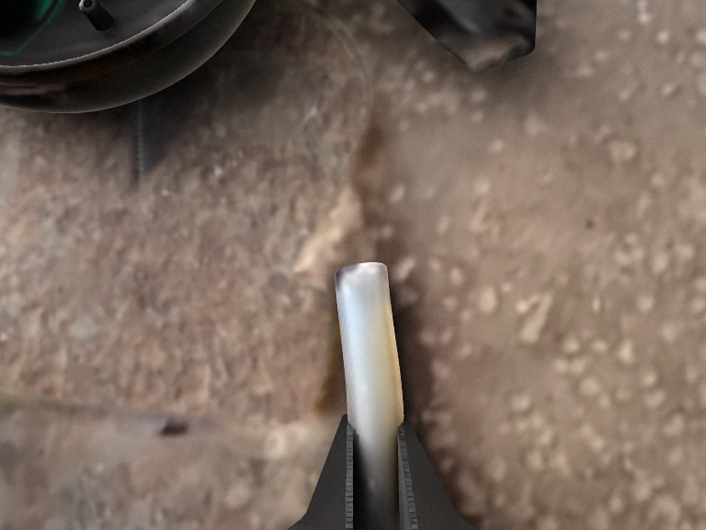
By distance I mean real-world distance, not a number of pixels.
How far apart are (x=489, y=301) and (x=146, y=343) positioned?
82mm

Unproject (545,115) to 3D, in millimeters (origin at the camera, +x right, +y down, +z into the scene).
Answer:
(50, -39, 127)

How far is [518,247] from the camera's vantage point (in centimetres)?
11.9

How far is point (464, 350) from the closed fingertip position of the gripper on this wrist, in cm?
2.6

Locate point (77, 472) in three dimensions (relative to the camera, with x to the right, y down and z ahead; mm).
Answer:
(-62, 47, 110)

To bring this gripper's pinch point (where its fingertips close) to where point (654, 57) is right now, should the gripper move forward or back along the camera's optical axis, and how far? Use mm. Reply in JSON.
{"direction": "forward", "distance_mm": 20}

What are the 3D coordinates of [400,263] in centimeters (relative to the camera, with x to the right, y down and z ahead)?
(1.1, 0.0, 11.8)

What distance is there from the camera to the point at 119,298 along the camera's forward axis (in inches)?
4.63

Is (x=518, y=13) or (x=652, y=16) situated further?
(x=652, y=16)

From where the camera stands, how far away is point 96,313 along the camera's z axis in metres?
0.117

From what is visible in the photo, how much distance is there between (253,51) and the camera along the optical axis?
130mm

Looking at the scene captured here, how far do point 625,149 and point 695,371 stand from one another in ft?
0.185

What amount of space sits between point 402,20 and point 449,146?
0.038m

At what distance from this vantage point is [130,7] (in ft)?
0.339

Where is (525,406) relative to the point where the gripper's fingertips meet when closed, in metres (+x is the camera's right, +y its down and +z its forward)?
(0.035, -0.001, 0.001)

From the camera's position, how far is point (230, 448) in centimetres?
11.1

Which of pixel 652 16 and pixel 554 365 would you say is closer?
pixel 554 365

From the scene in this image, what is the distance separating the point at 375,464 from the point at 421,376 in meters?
0.024

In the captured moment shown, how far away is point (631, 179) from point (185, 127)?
0.375 ft

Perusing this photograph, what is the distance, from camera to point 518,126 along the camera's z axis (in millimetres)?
126

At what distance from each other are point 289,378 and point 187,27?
8.0 centimetres

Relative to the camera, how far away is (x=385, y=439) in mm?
100

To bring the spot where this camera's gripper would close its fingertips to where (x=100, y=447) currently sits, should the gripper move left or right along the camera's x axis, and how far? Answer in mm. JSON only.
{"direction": "left", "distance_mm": 62}

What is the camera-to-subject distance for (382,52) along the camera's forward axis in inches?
5.09

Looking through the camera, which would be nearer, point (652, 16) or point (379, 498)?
point (379, 498)
